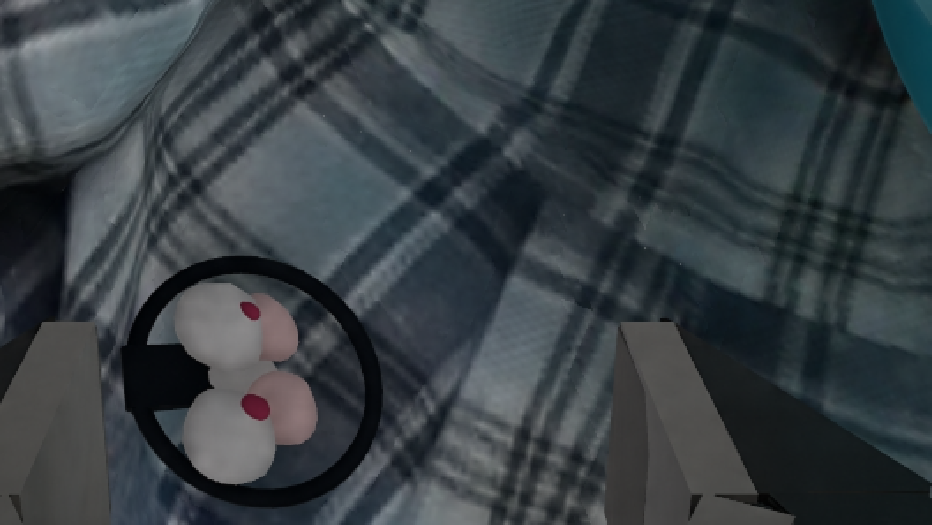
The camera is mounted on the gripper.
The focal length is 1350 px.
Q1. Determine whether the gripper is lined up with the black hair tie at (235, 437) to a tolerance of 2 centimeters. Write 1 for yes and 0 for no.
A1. 0

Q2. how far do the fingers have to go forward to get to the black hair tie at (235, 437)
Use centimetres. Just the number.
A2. 6

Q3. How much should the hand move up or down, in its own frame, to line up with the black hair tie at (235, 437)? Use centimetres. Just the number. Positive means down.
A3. 4

